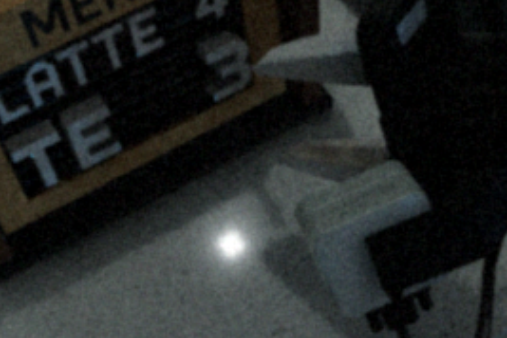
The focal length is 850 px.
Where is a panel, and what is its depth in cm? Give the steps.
Pixel: (169, 67)
Edge pixels: (0, 142), (240, 22)
Size in the image = √((240 - 0)² + (142 - 22)²) = 268 px
Actual size ≈ 13.1 cm
Depth = focal length · actual size / size in the image = 850 · 13.1 / 268 = 41.5 cm
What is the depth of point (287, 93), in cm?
48.2
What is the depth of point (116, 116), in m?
0.425
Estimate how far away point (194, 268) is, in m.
0.453
